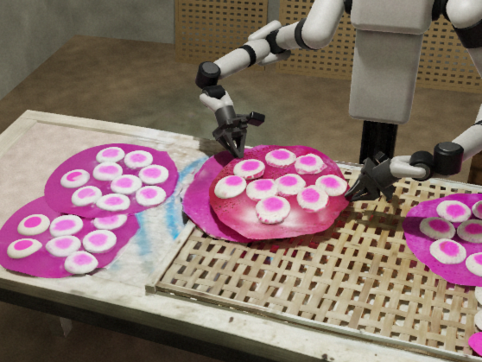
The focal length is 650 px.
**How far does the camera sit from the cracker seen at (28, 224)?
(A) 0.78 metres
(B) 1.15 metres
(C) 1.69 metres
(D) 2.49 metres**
(C)

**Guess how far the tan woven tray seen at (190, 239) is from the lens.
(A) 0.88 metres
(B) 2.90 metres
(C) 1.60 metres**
(C)

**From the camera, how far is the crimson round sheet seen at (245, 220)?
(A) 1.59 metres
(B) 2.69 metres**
(A)

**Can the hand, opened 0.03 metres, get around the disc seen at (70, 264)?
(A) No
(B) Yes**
(A)

